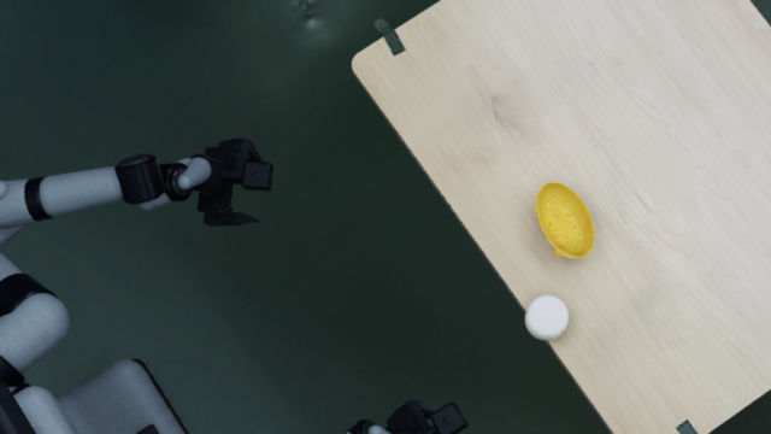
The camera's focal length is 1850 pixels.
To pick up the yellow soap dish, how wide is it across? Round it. 8cm
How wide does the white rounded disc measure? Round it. 7cm
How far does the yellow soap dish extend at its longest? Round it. 13cm
